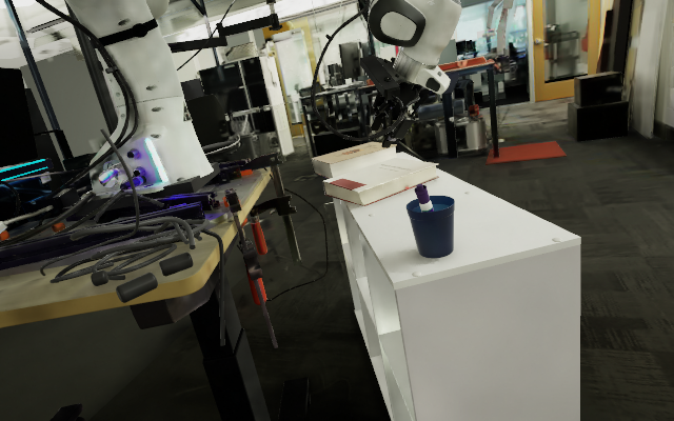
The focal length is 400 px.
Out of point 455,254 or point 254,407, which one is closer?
point 455,254

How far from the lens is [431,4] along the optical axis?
2.484 feet

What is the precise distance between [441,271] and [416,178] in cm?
45.0

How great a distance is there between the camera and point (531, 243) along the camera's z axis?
0.609 metres

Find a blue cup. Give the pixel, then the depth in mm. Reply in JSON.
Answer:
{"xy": [437, 237], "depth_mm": 604}

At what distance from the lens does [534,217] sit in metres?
0.698

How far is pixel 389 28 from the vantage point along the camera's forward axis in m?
0.776

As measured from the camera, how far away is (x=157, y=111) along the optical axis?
2.131 feet

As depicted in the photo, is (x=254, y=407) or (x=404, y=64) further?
(x=404, y=64)

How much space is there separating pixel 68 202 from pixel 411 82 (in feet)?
2.520

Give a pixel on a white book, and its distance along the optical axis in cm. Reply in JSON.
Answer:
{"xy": [405, 173], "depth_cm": 98.5}

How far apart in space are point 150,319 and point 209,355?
0.213m

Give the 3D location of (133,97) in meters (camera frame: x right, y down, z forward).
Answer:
(-0.323, -0.180, 0.627)

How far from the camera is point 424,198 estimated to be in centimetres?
58.1

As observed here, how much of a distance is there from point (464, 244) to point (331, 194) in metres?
0.488

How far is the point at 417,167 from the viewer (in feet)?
3.318

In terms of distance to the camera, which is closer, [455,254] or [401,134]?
[455,254]

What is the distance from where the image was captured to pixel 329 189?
1.072m

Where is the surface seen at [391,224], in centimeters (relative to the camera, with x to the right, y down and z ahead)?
(10.9, 2.9, 79.6)
